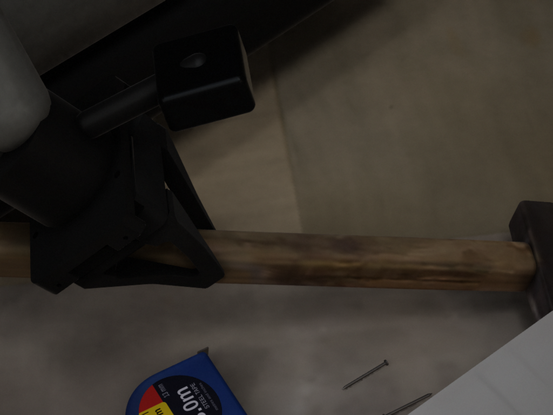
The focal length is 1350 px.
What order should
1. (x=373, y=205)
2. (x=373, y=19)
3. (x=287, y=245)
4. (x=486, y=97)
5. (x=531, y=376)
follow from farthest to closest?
(x=373, y=19)
(x=486, y=97)
(x=373, y=205)
(x=287, y=245)
(x=531, y=376)

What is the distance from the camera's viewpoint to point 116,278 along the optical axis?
0.680 meters

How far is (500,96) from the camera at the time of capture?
92.4cm

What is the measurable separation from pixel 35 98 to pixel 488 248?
27.7 centimetres

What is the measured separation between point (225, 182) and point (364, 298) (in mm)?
131

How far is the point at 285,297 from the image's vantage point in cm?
80.6

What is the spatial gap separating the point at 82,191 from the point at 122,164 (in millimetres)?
23

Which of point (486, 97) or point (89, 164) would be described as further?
point (486, 97)

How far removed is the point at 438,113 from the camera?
2.999ft

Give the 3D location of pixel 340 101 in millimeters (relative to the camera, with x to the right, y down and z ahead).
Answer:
(44, -72, 924)

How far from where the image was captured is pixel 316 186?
2.852 feet

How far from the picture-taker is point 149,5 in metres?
0.786

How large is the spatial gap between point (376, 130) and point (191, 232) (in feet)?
0.864

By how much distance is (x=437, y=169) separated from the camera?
87.7 centimetres

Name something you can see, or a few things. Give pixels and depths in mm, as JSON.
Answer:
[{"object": "wooden handle", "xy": [247, 265], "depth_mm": 715}]

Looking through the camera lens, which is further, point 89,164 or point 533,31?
point 533,31

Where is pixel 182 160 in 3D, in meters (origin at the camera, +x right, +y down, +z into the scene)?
(-0.062, -0.031, 0.888)

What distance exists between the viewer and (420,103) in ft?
3.022
